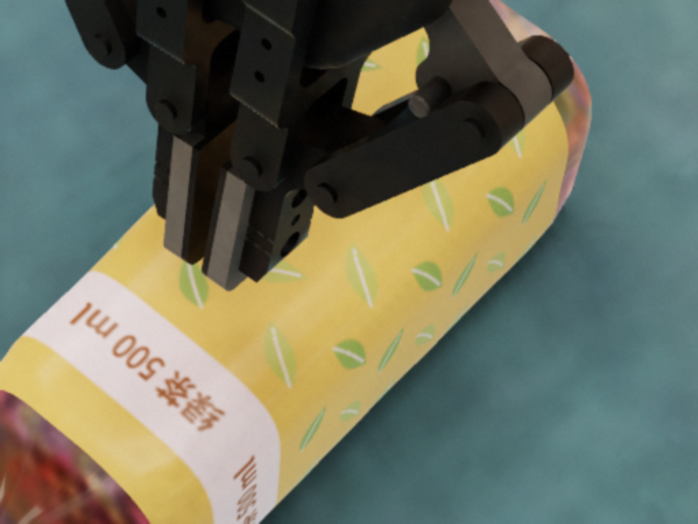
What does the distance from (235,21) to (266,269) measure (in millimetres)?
67

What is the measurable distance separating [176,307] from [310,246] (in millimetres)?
34

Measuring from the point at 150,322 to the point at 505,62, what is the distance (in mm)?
140

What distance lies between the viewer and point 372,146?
514 mm

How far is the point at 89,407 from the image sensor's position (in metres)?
0.59

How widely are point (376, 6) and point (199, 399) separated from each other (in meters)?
0.13

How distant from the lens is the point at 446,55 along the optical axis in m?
0.50

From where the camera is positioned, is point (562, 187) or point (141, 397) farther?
point (562, 187)

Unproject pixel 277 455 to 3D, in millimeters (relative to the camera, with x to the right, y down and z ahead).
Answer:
(-16, 44, 610)

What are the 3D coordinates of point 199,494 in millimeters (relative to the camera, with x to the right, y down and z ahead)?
(-33, 51, 591)

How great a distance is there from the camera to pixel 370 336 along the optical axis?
24.24 inches

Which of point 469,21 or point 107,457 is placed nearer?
point 469,21

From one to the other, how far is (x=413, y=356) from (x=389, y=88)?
6.5 cm

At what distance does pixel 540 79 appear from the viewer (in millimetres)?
497

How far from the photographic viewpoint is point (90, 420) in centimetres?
59.1

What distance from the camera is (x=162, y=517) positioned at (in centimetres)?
58.9

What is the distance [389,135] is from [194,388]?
10.9cm

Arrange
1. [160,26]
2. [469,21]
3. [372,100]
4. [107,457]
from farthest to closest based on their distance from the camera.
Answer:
[372,100] → [107,457] → [160,26] → [469,21]

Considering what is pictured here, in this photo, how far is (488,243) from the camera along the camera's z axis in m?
0.64

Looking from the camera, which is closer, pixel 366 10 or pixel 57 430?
pixel 366 10

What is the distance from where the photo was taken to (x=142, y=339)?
601mm

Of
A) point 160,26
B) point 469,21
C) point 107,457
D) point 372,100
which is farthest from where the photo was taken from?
point 372,100

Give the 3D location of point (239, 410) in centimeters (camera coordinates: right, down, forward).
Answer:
(-2.4, 3.3, 59.6)
